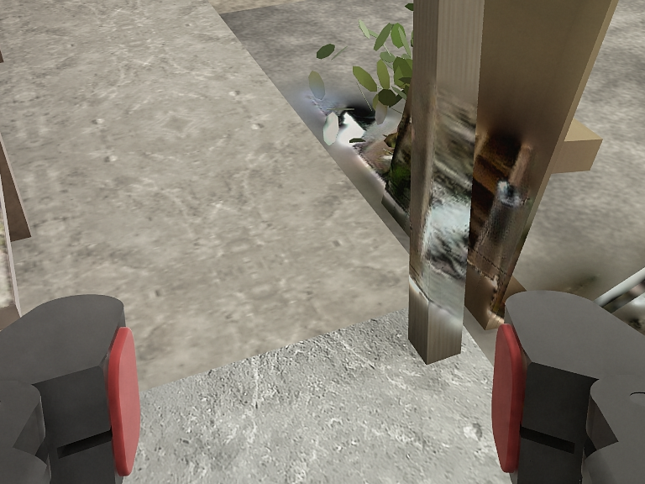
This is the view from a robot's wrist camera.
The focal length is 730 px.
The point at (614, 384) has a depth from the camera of 15 cm.
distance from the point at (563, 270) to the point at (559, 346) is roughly 198 cm
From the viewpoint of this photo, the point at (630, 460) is 13 cm away.
